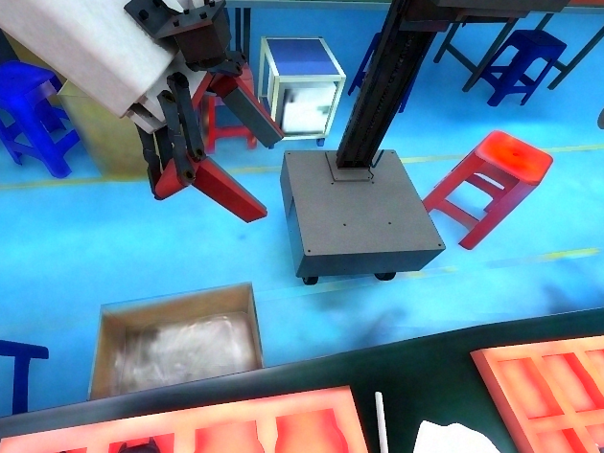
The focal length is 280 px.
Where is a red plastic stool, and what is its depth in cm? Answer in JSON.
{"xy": [512, 162], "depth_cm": 129.5}
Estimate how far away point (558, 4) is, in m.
0.558
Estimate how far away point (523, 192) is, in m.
1.260
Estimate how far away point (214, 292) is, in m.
0.741
